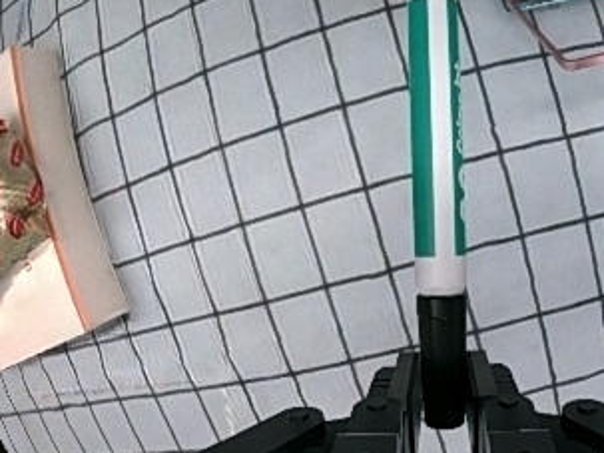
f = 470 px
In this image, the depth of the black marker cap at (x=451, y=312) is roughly 13.2 cm.
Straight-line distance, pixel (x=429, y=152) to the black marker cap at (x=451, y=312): 4.8 cm.
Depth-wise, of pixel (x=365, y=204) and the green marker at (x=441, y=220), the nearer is the green marker at (x=441, y=220).
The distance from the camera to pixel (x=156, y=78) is 28.9 cm.
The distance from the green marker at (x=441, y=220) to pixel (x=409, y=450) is 6.6 cm.
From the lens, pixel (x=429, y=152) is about 13.4 cm away.
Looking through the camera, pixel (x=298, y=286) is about 27.6 cm away.
